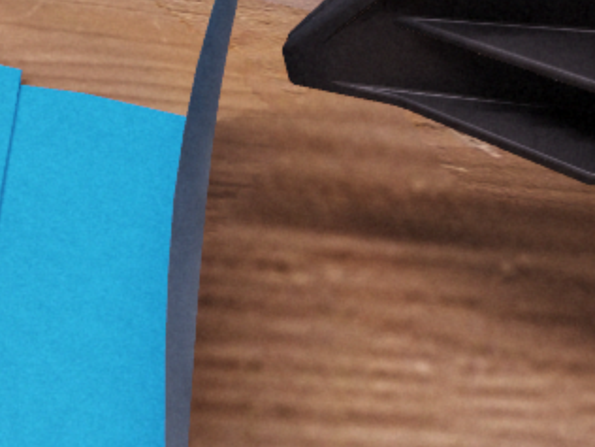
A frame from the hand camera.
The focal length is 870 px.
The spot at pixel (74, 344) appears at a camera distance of 0.264 m.
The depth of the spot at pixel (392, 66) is 0.197 m.
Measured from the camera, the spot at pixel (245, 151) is 0.319 m away.
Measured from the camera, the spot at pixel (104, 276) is 0.277 m away.
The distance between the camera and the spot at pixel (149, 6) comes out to 0.338 m.
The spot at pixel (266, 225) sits 0.307 m from the camera.
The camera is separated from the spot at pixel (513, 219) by 0.339 m.
